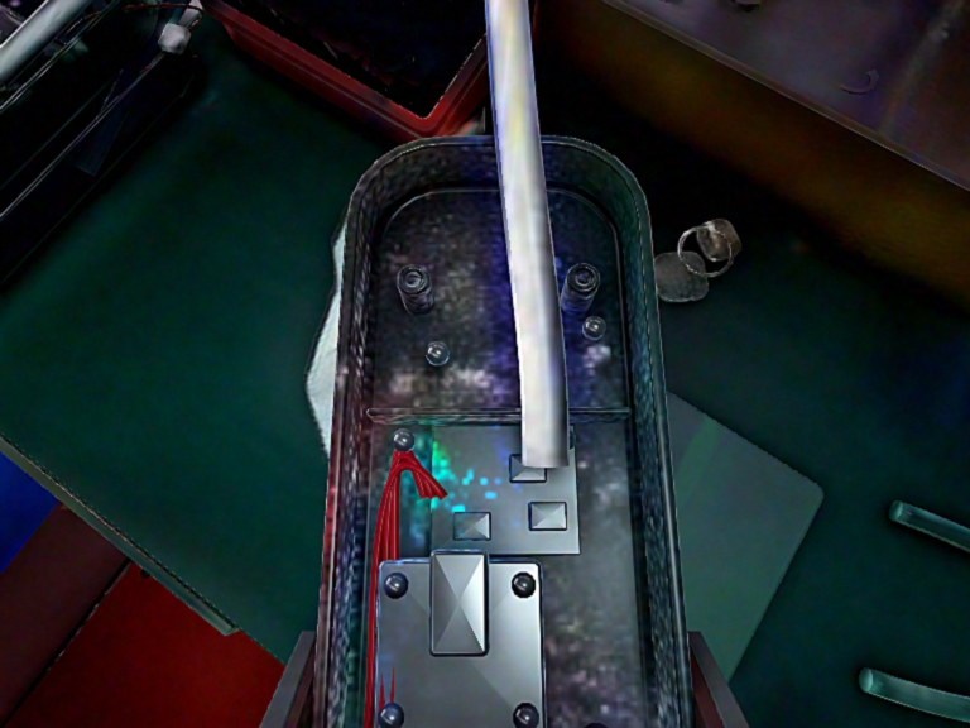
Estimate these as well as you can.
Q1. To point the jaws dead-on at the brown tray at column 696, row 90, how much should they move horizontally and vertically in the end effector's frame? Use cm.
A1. Right by 8.6 centimetres, then up by 13.4 centimetres

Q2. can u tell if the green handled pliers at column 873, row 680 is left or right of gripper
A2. Right

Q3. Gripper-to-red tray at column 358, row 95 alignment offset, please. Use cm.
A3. Left by 6.0 centimetres, then up by 13.3 centimetres

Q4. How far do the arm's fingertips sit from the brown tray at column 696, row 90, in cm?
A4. 23.6 centimetres

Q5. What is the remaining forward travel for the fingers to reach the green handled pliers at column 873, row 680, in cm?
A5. 7.0 centimetres

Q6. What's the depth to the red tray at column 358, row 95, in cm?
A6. 26.7 centimetres

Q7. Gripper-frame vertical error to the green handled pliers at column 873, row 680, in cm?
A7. Down by 7.7 centimetres

